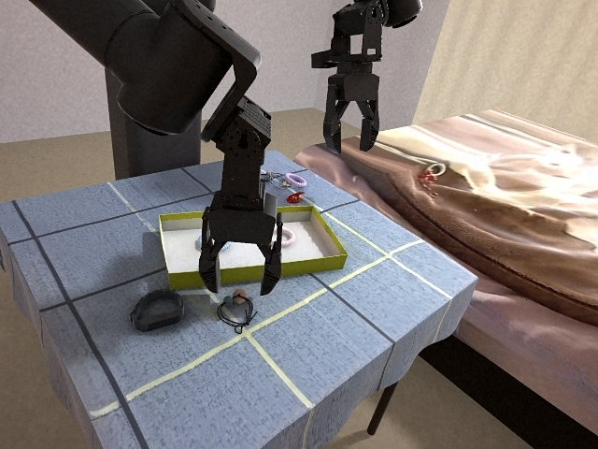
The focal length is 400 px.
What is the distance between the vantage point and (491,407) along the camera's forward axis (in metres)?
1.090

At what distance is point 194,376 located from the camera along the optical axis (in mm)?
466

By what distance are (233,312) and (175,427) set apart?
0.173m

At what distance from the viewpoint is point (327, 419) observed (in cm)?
51.1

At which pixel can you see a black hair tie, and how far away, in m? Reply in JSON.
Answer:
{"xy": [237, 296], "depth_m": 0.567}

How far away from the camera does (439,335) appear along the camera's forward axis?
0.713 m

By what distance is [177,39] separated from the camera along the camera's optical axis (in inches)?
14.06

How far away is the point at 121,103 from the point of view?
393mm

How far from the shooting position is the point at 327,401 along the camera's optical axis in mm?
484

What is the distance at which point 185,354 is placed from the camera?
490mm

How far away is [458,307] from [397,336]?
20.5 centimetres

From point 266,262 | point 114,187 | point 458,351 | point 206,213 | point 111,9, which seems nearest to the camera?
point 111,9

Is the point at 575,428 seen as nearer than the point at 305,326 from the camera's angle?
No

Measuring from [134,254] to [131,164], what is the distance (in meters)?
0.333

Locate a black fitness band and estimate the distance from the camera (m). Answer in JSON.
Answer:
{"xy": [153, 322], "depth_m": 0.504}

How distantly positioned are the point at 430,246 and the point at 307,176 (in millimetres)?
338

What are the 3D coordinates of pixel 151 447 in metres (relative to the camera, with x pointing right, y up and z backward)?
(-0.145, -0.220, -0.394)

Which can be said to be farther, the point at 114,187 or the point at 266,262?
the point at 114,187

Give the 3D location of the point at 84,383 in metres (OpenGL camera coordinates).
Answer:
(-0.236, -0.174, -0.439)
